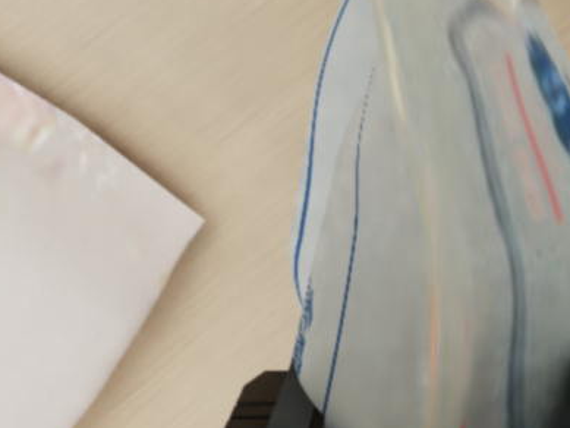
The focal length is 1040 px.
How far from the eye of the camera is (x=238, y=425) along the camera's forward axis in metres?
0.137

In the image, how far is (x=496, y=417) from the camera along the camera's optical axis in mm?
124

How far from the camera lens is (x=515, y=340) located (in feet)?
0.412

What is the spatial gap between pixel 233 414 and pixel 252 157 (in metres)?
0.194

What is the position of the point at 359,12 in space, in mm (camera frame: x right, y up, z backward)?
(16, 43, -221)

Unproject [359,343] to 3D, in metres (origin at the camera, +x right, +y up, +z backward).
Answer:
(0.009, -0.015, -0.121)

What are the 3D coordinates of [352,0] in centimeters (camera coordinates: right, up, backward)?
(1.5, 4.7, -22.7)

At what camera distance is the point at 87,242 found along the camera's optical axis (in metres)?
0.301

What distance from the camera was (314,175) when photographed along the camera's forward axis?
0.760 feet

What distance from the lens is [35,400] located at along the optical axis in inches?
11.98

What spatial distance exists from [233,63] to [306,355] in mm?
196

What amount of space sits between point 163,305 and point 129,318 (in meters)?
0.031

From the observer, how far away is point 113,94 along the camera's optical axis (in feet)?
1.051

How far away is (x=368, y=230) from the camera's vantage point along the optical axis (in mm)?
120

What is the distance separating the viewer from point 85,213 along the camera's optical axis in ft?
0.993
